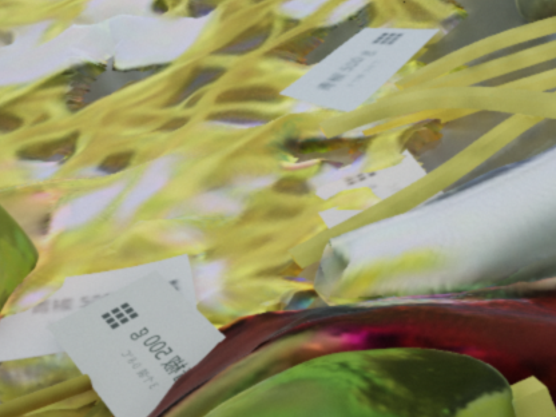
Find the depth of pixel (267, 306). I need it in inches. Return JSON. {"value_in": 14.8}
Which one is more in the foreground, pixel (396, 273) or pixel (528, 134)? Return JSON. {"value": "pixel (396, 273)"}
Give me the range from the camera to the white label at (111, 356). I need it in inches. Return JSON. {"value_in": 12.8}
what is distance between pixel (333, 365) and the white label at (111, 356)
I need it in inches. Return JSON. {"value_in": 4.3}
